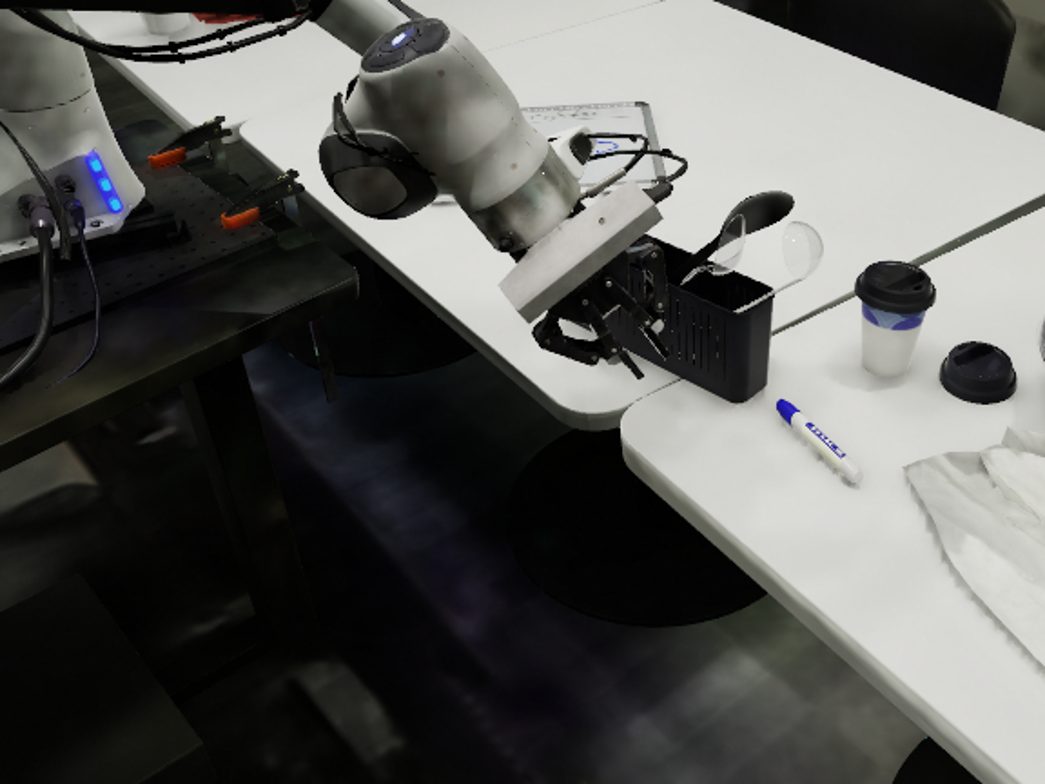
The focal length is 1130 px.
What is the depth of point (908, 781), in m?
1.62
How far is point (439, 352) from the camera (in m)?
2.46
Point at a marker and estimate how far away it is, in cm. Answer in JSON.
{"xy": [844, 467], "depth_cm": 104.7}
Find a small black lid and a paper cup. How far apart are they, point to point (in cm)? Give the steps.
Small black lid: at (984, 380), depth ~ 113.6 cm
Paper cup: at (893, 354), depth ~ 115.8 cm
Gap across the image ~ 9.1 cm
Depth gap = 115.8 - 113.6 = 2.2 cm
Distance = sqrt(gap across the image**2 + depth gap**2) = sqrt(9.1**2 + 2.2**2) = 9.4 cm
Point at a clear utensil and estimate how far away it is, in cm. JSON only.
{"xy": [730, 256], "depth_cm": 108.1}
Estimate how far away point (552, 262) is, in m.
0.86
